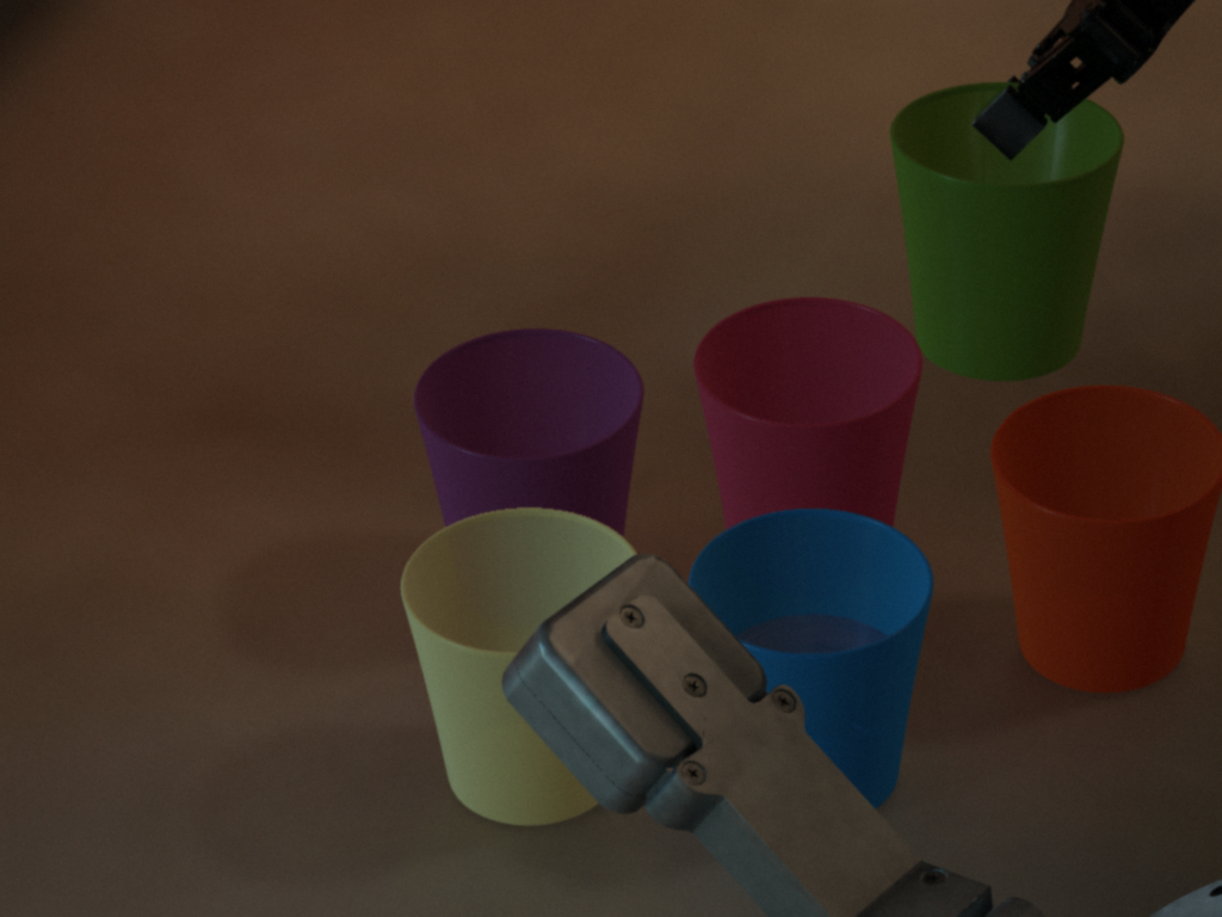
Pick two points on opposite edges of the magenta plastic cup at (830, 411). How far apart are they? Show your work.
Actual span ≈ 7.1 cm
Edges: (704, 413), (912, 410)
Apparent span = √((912 - 704)² + (413 - 410)²) = 208 px
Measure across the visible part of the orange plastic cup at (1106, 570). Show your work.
Actual span ≈ 10.4 cm
Edges: (1106, 385), (1106, 693)
Apparent span = 693 - 385 = 308 px
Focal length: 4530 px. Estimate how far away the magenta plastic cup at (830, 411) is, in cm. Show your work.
Depth = focal length × actual span / apparent span = 4530 × 7.1 / 208 = 154.6 cm
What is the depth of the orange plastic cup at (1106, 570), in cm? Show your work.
Depth = focal length × actual span / apparent span = 4530 × 10.4 / 308 = 153.0 cm
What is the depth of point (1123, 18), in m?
1.491
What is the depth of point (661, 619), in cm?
97.6
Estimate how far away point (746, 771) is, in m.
0.964
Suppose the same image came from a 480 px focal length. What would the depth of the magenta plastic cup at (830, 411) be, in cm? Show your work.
Depth = focal length × actual span / apparent span = 480 × 7.1 / 208 = 16.4 cm
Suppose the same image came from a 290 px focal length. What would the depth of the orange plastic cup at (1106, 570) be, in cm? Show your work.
Depth = focal length × actual span / apparent span = 290 × 10.4 / 308 = 9.8 cm
